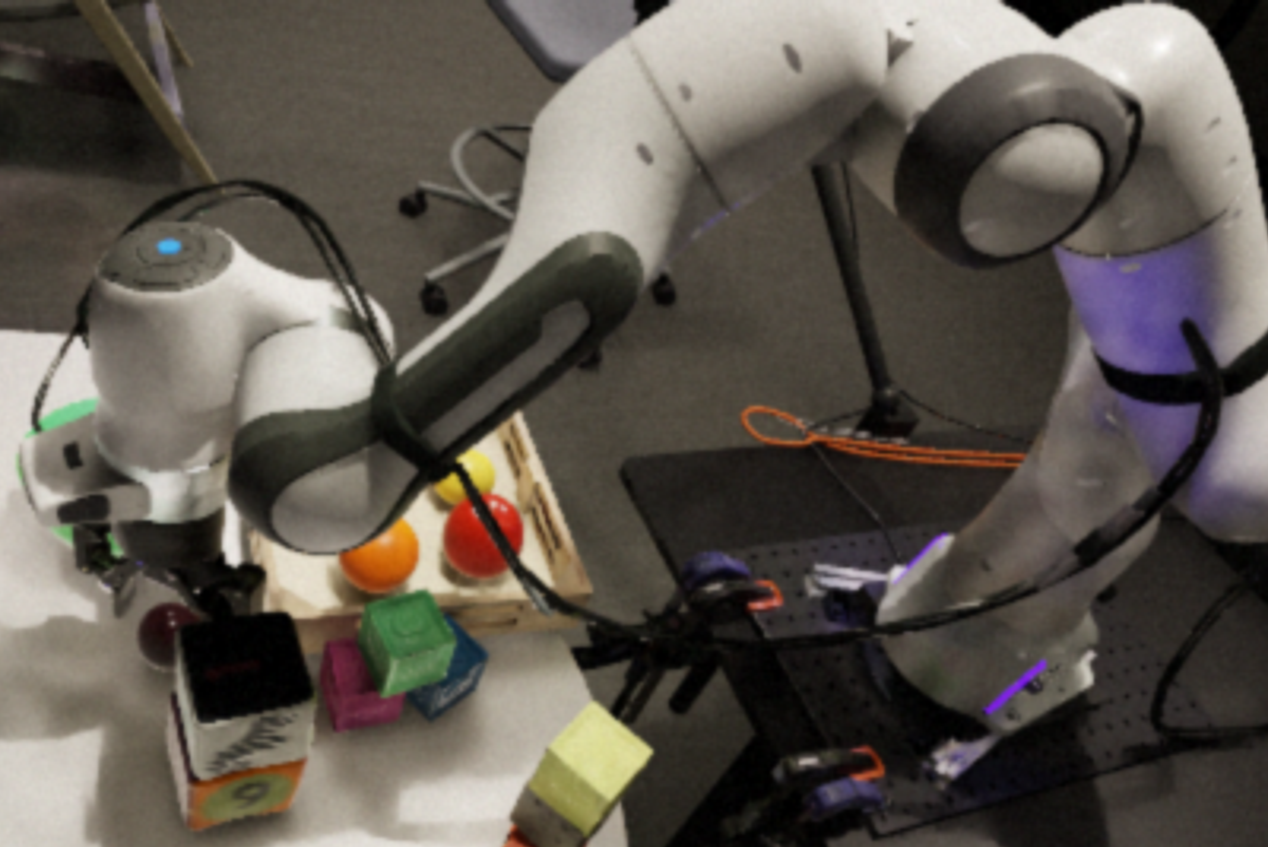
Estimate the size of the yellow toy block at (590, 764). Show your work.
True span ≈ 7.4 cm
Edge pixels: (554, 808), (624, 726)
Span in pixels = √((624 - 554)² + (808 - 726)²) = 108 px
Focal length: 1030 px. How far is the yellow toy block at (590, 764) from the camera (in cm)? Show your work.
Depth = focal length · true span / span in pixels = 1030 · 7.4 / 108 = 70.6 cm
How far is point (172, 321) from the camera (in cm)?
55.2
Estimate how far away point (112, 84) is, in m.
2.33
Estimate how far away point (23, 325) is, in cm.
209.7
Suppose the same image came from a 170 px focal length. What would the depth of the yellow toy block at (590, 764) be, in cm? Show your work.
Depth = focal length · true span / span in pixels = 170 · 7.4 / 108 = 11.6 cm
